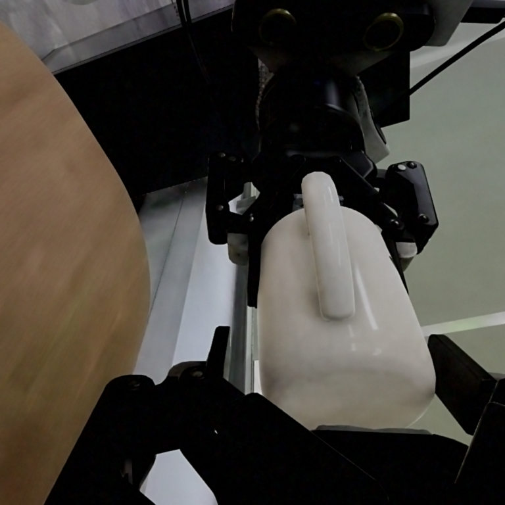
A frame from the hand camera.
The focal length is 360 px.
1. How much left-right adjustment before the fingers are lined up with the point at column 0, row 185?
A. 29.8 cm to the right B. 29.8 cm to the left
B
2. Distance between end-effector fingertips and the point at column 21, row 131?
A. 82.1 cm B. 42.8 cm
B
3. Q: how far are the fingertips from the point at column 418, row 169?
A. 23.0 cm B. 7.8 cm C. 13.4 cm
C
